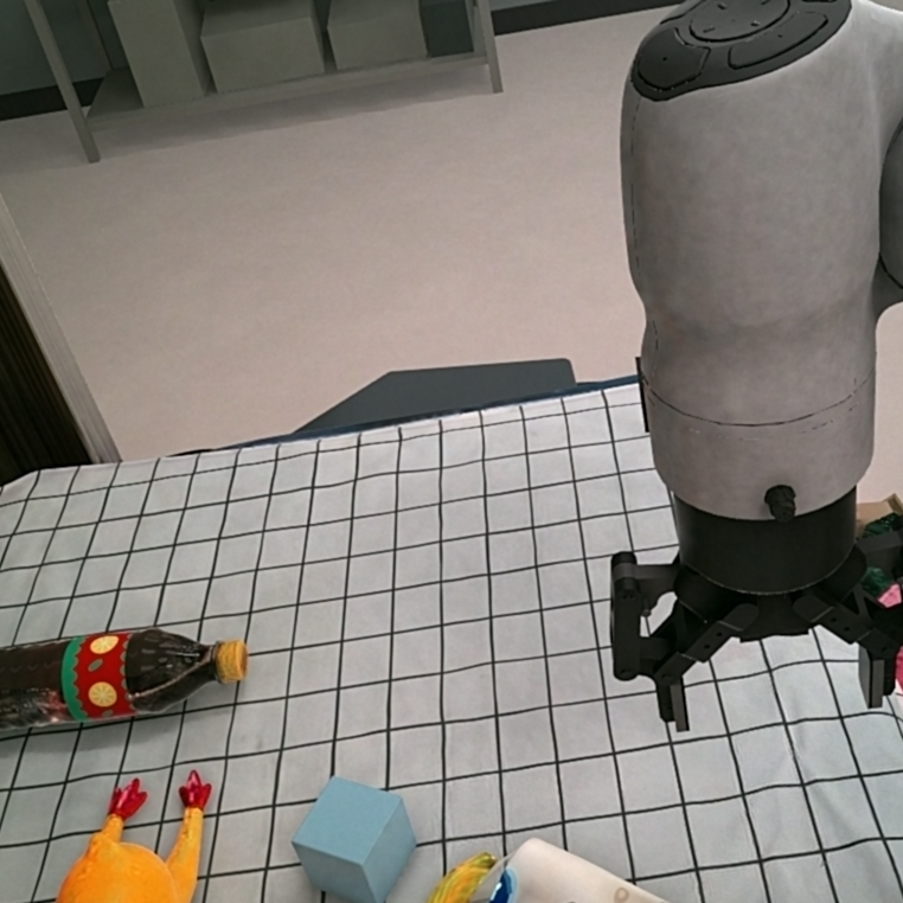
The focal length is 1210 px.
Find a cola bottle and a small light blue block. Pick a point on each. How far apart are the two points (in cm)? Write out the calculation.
Cola bottle: pixel (78, 673), depth ≈ 84.5 cm
Small light blue block: pixel (345, 837), depth ≈ 71.8 cm
Gap across the image ≈ 22.1 cm
Depth gap = 84.5 - 71.8 = 12.7 cm
Straight-line distance = sqrt(gap across the image^2 + depth gap^2) = sqrt(22.1^2 + 12.7^2) = 25.5 cm
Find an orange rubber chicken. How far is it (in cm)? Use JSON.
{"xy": [136, 885], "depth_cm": 70.2}
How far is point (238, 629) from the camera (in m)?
0.94
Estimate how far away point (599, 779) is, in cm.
78.8
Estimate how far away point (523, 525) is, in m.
0.99
